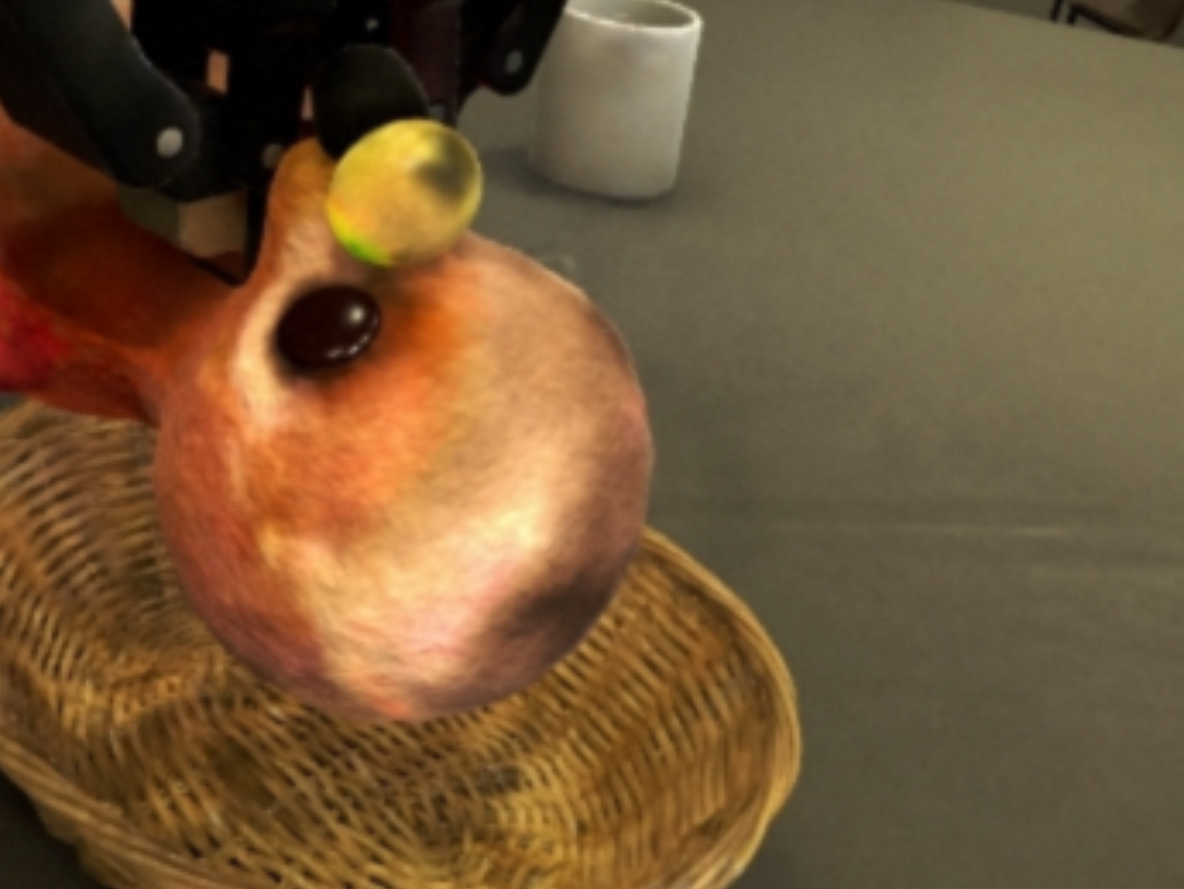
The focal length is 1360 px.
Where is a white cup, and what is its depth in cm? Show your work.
Pixel: (592, 56)
Edges: (539, 82), (685, 107)
Apparent span = sqrt((685 - 539)**2 + (107 - 82)**2) = 148 px
Real span ~ 7.9 cm
Distance from the camera = focal length * real span / apparent span = 1360 * 7.9 / 148 = 72.6 cm
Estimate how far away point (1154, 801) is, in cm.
37.9
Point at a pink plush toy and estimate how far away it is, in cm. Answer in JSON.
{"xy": [458, 406], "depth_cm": 18.7}
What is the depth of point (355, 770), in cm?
34.1
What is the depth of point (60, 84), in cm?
16.7
